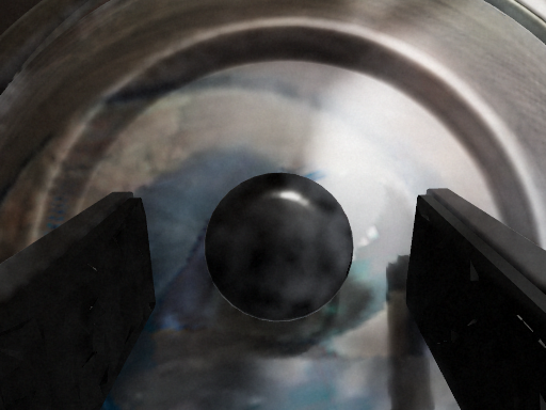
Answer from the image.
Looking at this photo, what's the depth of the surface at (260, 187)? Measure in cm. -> Approximately 7.6 centimeters.
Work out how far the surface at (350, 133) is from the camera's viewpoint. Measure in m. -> Approximately 0.098 meters.
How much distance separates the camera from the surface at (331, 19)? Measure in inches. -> Approximately 3.9 inches.
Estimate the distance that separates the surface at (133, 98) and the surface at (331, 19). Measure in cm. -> Approximately 5.3 centimeters.
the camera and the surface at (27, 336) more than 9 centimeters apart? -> Nope.
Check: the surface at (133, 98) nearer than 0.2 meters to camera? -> Yep.
